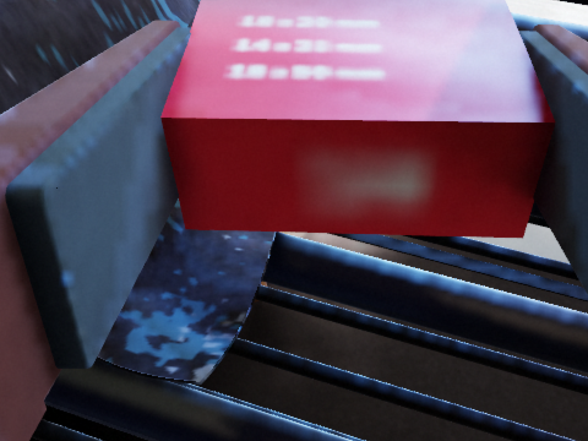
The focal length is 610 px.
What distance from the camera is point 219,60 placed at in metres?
0.092

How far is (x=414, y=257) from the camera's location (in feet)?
2.502

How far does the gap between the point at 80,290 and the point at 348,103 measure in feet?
0.141

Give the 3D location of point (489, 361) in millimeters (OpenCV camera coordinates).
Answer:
(138, 100, 421)

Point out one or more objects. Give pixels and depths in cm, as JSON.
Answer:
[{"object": "red box", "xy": [276, 82], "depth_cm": 8.7}]

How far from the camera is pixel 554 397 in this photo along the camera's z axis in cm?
63.2

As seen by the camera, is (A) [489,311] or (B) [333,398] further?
(B) [333,398]

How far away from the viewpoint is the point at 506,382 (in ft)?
2.124

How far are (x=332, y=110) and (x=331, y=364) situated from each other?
622 mm

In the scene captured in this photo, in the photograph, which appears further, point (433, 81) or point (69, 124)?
point (433, 81)

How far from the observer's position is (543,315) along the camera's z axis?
13.9 cm

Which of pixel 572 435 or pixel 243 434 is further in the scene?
pixel 572 435

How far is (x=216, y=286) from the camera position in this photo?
141 mm

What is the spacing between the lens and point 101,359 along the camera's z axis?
5.27 inches

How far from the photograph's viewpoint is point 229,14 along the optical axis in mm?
103

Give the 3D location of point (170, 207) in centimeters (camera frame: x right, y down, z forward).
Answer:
(-1.7, -0.2, 8.7)

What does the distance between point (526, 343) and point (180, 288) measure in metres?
0.081

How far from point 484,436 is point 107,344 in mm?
566
